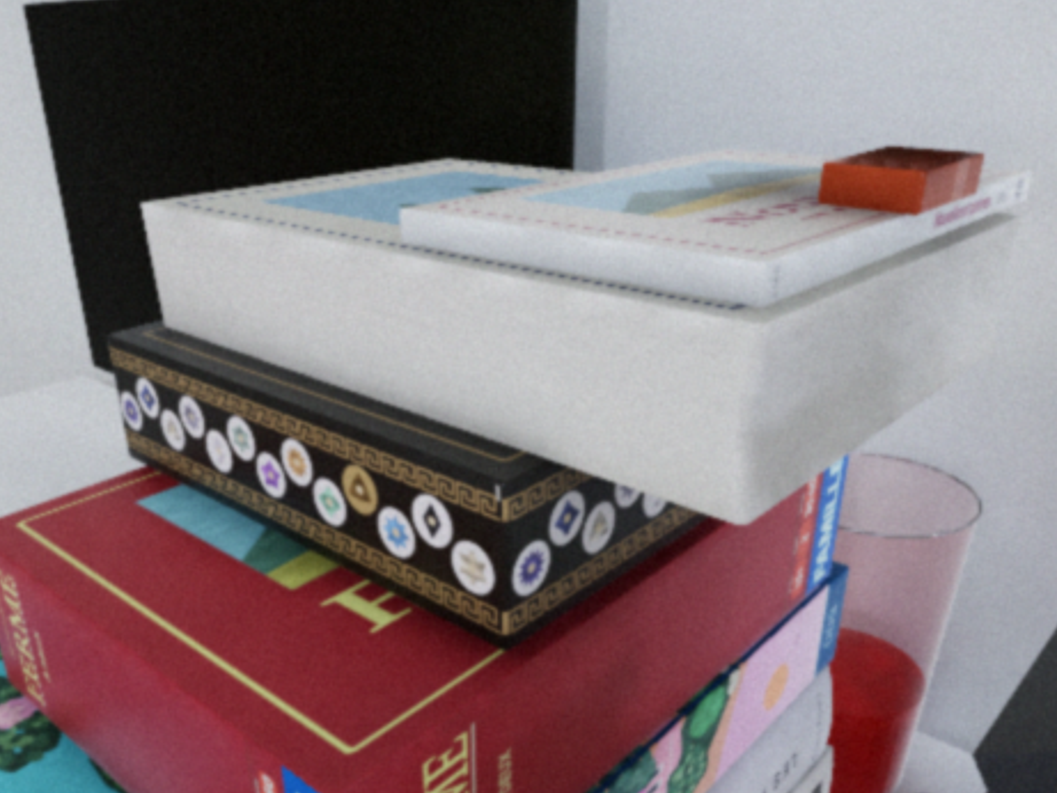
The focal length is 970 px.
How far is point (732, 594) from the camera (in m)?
0.335
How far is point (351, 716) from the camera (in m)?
0.233
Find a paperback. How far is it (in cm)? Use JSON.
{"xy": [753, 241], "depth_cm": 21.4}
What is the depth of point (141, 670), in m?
0.259
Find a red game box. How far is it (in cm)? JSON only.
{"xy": [439, 775], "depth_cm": 23.5}
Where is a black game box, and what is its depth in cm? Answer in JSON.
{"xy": [500, 555], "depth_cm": 24.1}
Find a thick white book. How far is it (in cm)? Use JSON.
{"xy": [349, 324], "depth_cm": 28.1}
